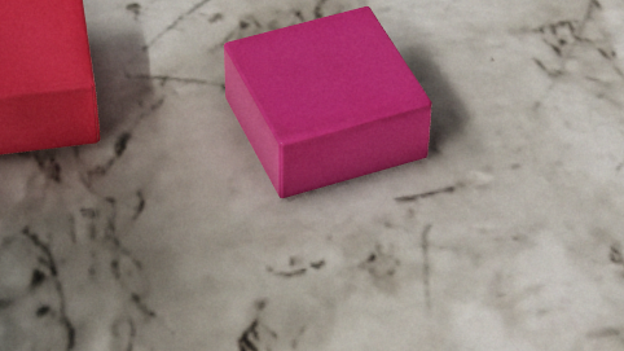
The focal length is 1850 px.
Operator: What's the camera depth reading for the pinkish-red block at 47,92? Roughly is fine.
Robot: 13 in
Operator: Is the spot at 572,339 farther from the camera than the spot at 557,49, or is it the other way around?
Robot: The spot at 557,49
Operator: Is the magenta block at 290,100 at less than 8 in from the camera? Write 1 for yes and 0 for no.
Robot: 0
Operator: If you stretched a string from the magenta block at 290,100 straight to the pinkish-red block at 47,92, how long would it be? Roughly is fine.
Robot: 2 in
Operator: Report the depth value at the spot at 620,215. Roughly is fine.
Robot: 13 in
Operator: Need the closer of the spot at 130,338 and the spot at 598,73 to the camera.
Robot: The spot at 130,338
Operator: Distance between the spot at 165,47 and the spot at 572,339 please
Roughly is fine.
Robot: 4 in
